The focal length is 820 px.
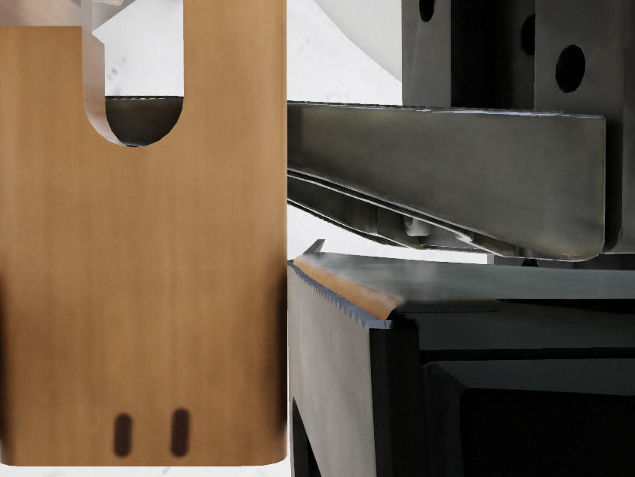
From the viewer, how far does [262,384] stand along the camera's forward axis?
7.6 cm

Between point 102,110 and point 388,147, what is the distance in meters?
0.041

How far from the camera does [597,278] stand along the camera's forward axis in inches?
1.01

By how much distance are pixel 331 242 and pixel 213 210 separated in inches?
12.07

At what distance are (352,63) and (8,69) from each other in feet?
1.064

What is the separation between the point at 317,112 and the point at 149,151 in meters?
0.038

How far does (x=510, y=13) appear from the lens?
14.7 centimetres

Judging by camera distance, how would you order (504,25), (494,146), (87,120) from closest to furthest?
(87,120) → (494,146) → (504,25)

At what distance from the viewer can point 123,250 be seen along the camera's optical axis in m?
0.075

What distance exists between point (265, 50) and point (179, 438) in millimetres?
37

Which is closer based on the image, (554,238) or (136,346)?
(136,346)

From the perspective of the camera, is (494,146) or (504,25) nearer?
(494,146)

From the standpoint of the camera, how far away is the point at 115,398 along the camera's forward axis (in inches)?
2.98

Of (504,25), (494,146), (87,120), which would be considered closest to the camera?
(87,120)

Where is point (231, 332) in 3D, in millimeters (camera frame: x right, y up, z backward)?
(-8, -9, -76)

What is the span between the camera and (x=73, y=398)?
7.6cm

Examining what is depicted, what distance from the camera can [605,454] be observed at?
23 millimetres

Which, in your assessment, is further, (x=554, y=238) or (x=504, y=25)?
(x=504, y=25)

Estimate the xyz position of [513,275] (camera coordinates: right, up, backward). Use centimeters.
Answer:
(0.7, -0.1, -3.0)

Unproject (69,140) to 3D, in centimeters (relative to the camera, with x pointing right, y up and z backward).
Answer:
(-2.3, 0.9, -7.5)

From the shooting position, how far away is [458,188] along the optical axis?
109 mm

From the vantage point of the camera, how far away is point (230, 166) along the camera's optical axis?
0.246ft
